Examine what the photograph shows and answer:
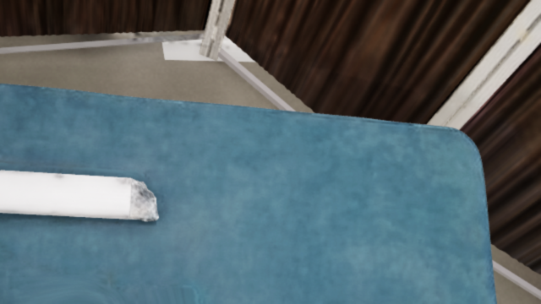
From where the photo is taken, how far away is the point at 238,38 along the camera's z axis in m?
1.958

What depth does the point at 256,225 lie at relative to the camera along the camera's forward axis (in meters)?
1.152

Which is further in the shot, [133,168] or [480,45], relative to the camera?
[480,45]

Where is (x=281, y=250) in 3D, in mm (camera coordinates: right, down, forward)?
(14, 134, 1145)

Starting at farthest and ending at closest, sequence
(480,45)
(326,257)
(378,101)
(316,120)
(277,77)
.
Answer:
1. (277,77)
2. (378,101)
3. (480,45)
4. (316,120)
5. (326,257)

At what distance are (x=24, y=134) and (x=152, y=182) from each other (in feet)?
0.604

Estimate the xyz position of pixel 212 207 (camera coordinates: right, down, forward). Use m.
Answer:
(-0.079, 0.075, 1.150)

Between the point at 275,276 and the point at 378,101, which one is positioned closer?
the point at 275,276

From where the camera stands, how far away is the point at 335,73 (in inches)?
69.97

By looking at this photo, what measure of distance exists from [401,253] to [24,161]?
53.0 centimetres

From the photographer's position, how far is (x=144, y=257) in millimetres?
1103

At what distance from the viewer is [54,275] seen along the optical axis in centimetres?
107.0

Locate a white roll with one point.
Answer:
(35,192)

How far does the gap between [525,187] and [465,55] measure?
344 millimetres

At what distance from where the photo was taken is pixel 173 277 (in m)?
1.100

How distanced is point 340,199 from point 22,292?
445 mm

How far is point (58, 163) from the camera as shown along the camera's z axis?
1131 mm

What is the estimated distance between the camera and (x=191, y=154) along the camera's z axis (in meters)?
1.175
